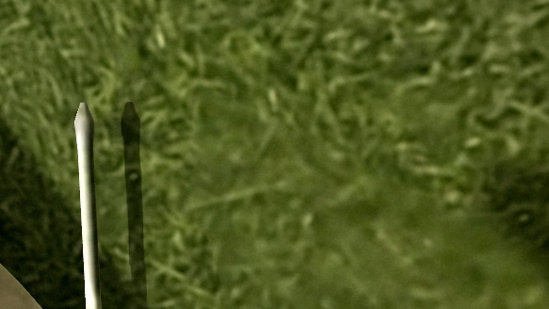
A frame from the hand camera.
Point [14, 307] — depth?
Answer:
7.7 in
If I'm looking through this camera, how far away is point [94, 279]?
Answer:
8.0 in
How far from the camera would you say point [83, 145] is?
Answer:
7.8 in
